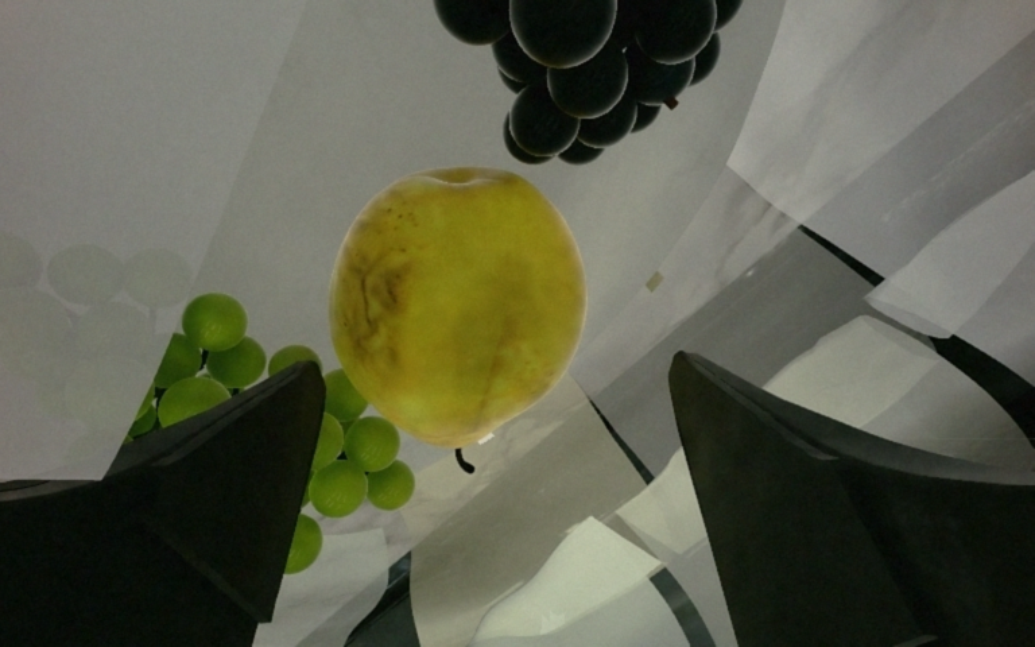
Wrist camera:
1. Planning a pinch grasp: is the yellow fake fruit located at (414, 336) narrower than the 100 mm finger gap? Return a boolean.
true
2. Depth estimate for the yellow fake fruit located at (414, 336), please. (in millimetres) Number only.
133
